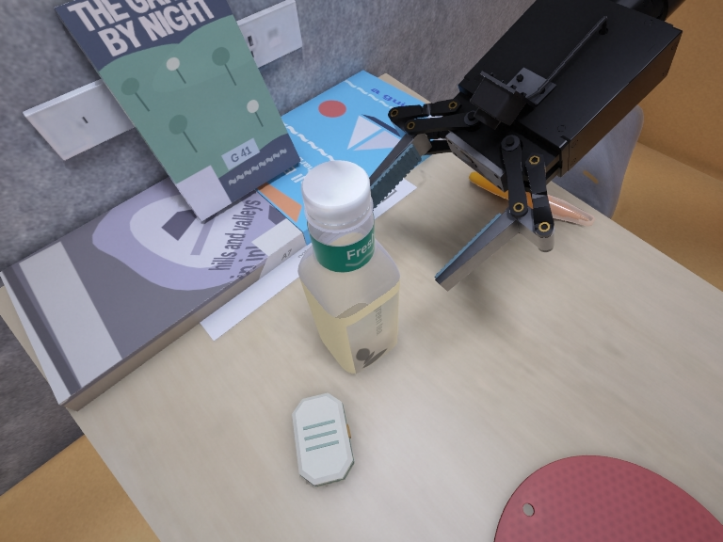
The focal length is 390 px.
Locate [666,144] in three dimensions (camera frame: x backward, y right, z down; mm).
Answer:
(-871, 674, -279)

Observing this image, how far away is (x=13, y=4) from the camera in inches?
12.20

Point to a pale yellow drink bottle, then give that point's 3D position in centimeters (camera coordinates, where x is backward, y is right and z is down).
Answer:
(361,290), at (-25.2, 0.0, 1.2)

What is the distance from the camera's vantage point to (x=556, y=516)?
0.943 ft

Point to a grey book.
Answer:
(149, 269)

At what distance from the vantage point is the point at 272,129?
1.464 feet

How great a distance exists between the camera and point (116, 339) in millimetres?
367

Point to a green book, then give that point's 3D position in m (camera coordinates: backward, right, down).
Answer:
(210, 114), at (-0.405, -0.155, -0.161)

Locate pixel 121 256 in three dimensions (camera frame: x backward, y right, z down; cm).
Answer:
(-42.2, -25.6, -1.6)

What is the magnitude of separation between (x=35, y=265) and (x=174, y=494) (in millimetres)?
293

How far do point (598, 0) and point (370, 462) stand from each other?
1.200 ft

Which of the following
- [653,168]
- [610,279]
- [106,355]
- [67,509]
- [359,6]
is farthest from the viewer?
[653,168]

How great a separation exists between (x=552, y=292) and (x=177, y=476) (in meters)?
0.377

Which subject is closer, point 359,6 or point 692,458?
point 692,458

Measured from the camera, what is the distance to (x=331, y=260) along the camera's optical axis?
0.235 meters

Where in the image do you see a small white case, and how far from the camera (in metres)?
[332,442], 0.306 metres

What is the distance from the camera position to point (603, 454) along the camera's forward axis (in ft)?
1.021

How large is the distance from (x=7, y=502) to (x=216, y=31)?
72.8 cm

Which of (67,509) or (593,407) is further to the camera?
(67,509)

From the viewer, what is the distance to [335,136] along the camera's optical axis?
0.510m

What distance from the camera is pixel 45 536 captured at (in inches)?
22.17
